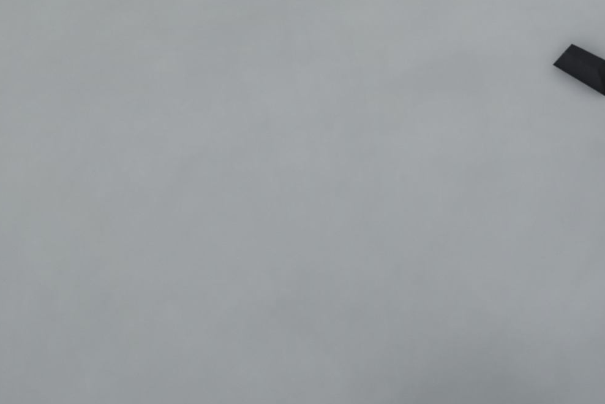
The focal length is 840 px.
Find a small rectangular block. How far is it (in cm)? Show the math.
Pixel: (601, 74)
Edge pixels: (580, 81), (596, 55)
Span in the image = √((596 − 580)² + (81 − 55)²) = 31 px
Actual span ≈ 2.0 cm
Distance from the camera = focal length × actual span ÷ span in the image = 840 × 2.0 ÷ 31 = 54.2 cm
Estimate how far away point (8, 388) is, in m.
0.52
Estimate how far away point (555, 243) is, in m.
0.48
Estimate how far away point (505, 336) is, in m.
0.45
